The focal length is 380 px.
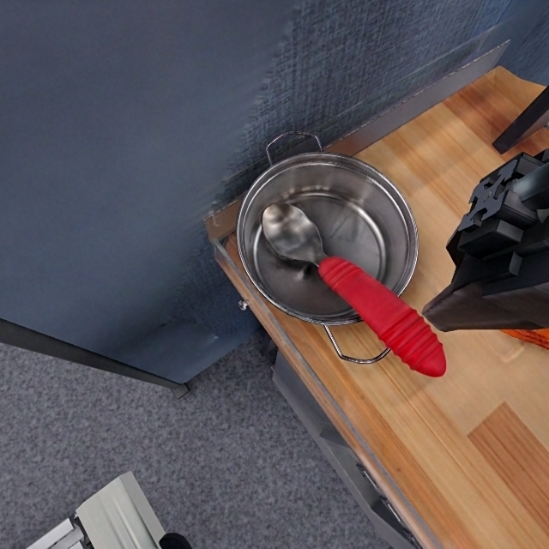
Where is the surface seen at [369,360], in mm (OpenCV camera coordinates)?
(47, 43, 190)

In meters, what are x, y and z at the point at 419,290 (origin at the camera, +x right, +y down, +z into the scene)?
(0.090, 0.010, 0.235)

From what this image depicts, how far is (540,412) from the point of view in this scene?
0.699 feet

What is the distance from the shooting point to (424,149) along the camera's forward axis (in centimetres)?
27.1

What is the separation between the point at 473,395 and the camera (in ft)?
0.70

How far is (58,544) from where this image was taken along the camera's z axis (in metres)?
0.20

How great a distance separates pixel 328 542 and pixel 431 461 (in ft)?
2.08

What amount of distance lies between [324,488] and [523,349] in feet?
2.05

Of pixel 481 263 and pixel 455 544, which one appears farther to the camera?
pixel 455 544

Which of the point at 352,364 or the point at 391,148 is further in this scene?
the point at 391,148

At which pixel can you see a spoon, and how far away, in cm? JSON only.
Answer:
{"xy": [384, 304], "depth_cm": 18.7}

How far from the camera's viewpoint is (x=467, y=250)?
0.07 metres

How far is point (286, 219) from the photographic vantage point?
0.24 meters

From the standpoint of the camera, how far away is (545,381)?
0.22 m

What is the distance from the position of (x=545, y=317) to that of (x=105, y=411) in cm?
84.0

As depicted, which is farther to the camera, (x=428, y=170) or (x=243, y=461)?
(x=243, y=461)

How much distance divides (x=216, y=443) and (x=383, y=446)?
0.62 m

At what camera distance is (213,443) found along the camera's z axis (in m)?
0.75
